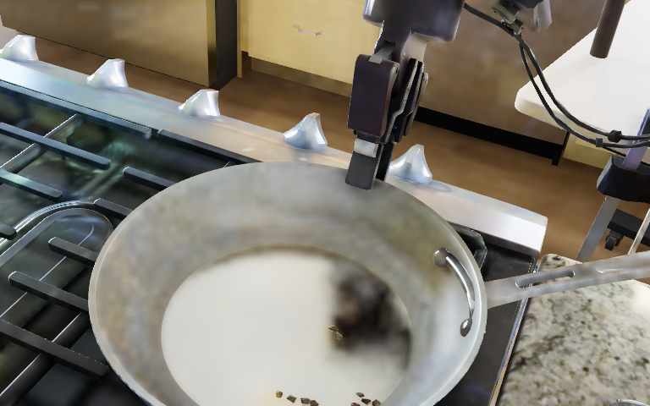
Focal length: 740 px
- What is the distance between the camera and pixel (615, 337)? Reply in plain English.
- The photo places pixel (615, 337) at a depth of 58.9 centimeters.
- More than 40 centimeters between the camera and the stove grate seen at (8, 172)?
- Yes
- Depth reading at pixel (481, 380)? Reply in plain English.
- Pixel (481, 380) lies at roughly 53.6 centimeters from the camera.
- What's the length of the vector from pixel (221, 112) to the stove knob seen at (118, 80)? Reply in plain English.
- Going straight from pixel (221, 112) to the stove knob seen at (118, 80) covers 167.9 centimeters.
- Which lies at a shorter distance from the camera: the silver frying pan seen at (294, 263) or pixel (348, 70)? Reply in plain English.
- Depth-wise, of the silver frying pan seen at (294, 263) and pixel (348, 70), the nearer is the silver frying pan seen at (294, 263).
